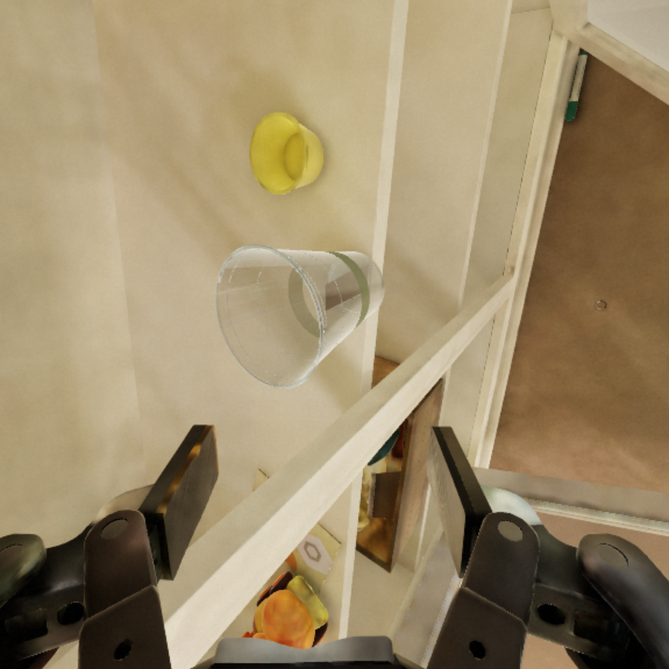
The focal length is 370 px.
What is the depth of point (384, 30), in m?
0.250
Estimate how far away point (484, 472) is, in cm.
90.8
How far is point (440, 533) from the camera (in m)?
0.780
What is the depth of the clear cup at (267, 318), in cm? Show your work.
Actual size ≈ 9.9 cm
Opposite edges: (231, 355), (333, 251)
Size in the image = √((333 - 231)² + (355 - 251)²) = 146 px
Depth = focal length · actual size / size in the image = 370 · 9.9 / 146 = 25.1 cm
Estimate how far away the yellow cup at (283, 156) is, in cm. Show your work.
Actual size ≈ 6.0 cm
Opposite edges: (252, 132), (314, 180)
Size in the image = √((314 - 252)² + (180 - 132)²) = 78 px
Depth = focal length · actual size / size in the image = 370 · 6.0 / 78 = 28.5 cm
